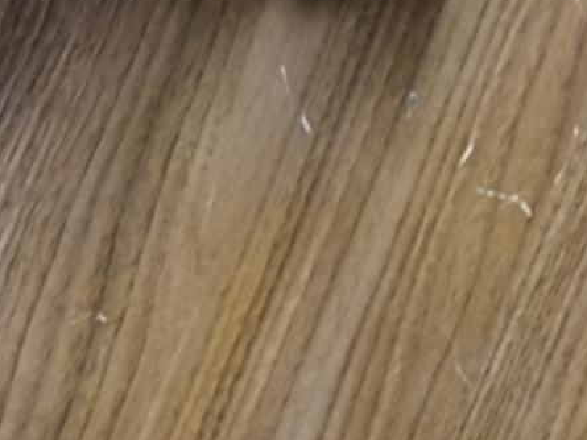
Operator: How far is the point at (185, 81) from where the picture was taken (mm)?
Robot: about 449mm
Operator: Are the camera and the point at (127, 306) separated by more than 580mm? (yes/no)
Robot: no
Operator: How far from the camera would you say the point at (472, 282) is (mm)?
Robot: about 444mm
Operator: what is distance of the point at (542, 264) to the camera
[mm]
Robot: about 440mm
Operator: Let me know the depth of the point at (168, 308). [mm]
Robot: about 457mm
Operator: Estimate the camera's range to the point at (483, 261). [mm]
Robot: about 443mm
